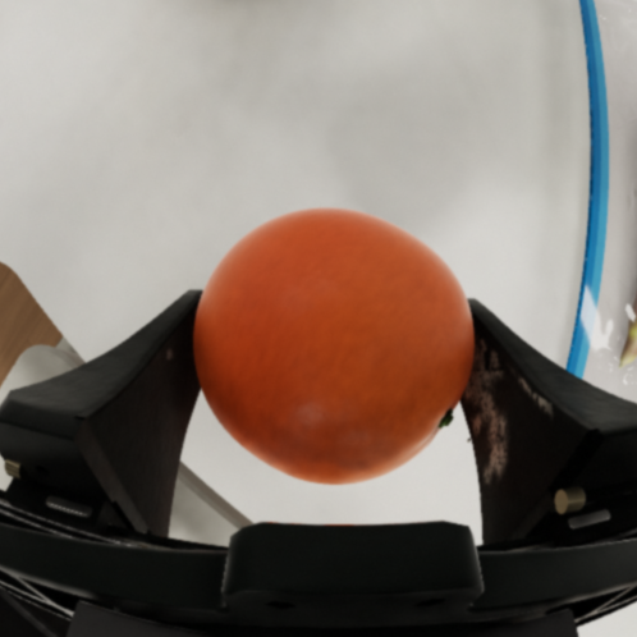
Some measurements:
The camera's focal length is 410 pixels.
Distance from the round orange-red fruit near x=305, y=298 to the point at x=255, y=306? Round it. 1 cm
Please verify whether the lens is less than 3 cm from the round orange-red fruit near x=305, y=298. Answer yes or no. no
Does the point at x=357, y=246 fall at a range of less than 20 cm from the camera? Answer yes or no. yes
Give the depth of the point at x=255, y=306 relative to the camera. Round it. 8 cm
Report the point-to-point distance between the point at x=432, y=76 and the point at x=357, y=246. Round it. 18 cm
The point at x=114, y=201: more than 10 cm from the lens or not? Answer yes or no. yes
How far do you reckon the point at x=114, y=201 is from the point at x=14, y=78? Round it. 14 cm
